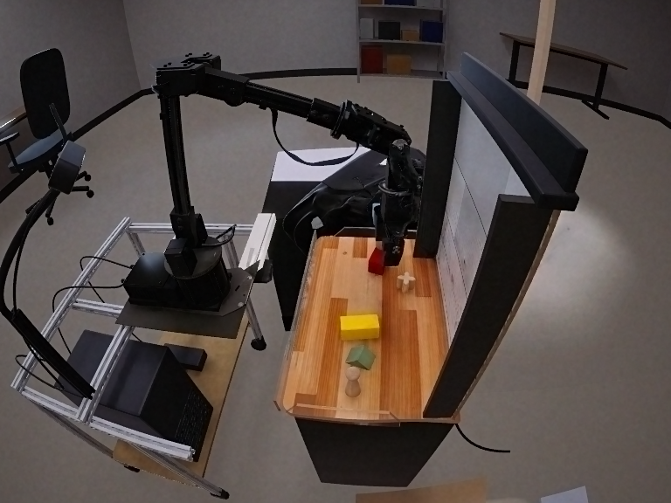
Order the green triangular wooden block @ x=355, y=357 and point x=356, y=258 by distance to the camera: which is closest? the green triangular wooden block @ x=355, y=357
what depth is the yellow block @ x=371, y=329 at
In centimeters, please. around 53.1 cm
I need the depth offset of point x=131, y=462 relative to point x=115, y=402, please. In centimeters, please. around 16.2 cm
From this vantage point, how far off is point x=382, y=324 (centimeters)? around 56.9 cm
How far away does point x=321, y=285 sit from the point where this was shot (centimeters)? around 64.1 cm
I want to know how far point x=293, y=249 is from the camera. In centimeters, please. around 96.7 cm
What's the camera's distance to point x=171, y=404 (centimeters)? around 61.3 cm
